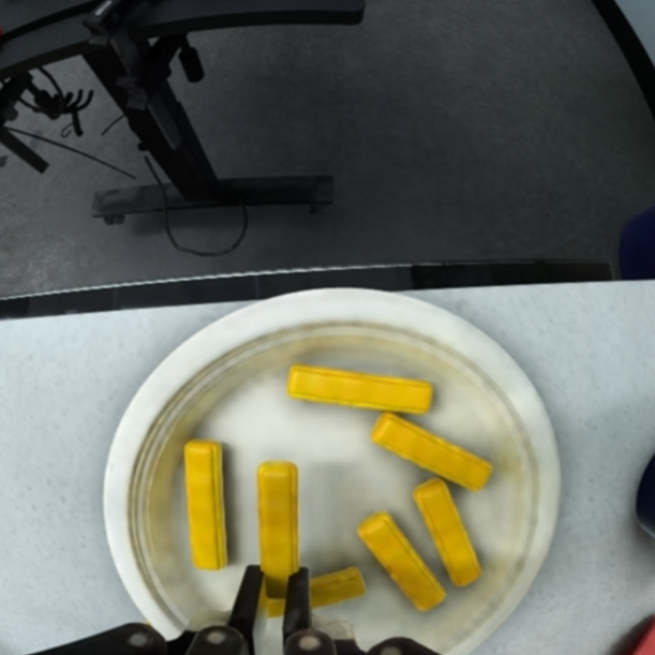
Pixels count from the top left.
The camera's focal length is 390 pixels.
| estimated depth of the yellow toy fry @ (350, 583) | 0.128 m |
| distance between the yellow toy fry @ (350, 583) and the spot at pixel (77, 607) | 0.138 m |
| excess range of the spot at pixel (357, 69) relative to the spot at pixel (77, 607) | 0.966 m |
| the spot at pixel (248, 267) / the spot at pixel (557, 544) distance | 0.973 m |
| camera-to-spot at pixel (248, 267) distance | 1.023 m |
